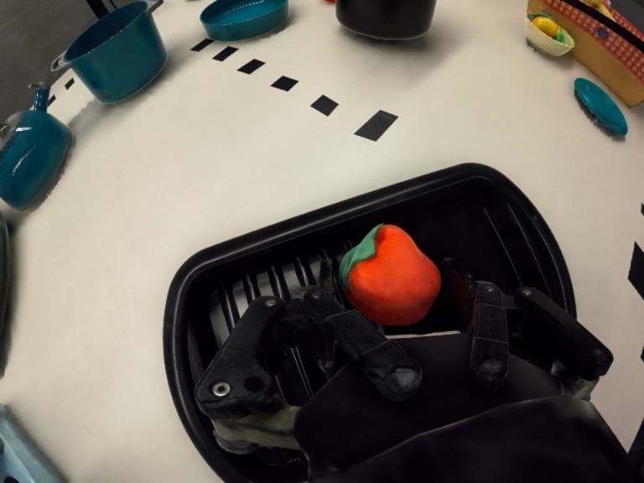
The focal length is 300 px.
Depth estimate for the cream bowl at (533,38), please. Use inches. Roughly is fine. Roughly 10 in
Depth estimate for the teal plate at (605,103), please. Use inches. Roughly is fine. Roughly 9 in
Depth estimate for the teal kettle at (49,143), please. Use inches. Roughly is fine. Roughly 8 in
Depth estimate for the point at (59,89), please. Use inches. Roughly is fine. Roughly 12 in
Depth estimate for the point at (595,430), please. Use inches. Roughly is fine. Roughly 1 in
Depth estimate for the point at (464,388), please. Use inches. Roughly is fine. Roughly 3 in
